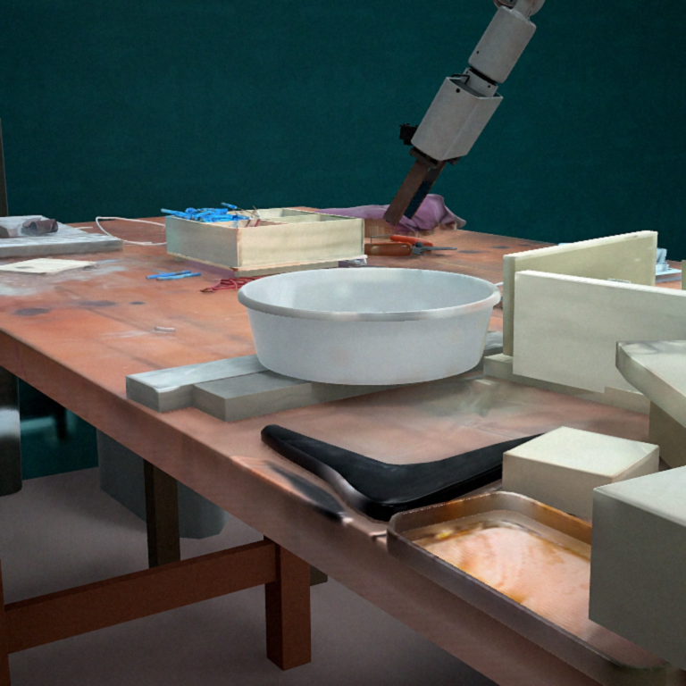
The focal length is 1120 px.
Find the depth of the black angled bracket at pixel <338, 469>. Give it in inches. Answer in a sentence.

From where the picture was taken, the black angled bracket at pixel <338, 469> is about 23.8 inches away.

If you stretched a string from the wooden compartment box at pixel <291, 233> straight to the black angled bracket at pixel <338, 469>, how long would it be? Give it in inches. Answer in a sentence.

The 3D distance between the wooden compartment box at pixel <291, 233> and the black angled bracket at pixel <338, 469> comes to 29.6 inches.

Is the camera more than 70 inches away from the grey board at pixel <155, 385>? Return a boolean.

false

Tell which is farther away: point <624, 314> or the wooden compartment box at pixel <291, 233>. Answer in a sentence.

Measured from the camera, the farther of point <624, 314> and the wooden compartment box at pixel <291, 233> is the wooden compartment box at pixel <291, 233>.

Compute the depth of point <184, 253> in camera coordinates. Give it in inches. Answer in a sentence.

The estimated depth of point <184, 253> from the camera is 55.2 inches.

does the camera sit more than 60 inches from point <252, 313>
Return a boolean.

false

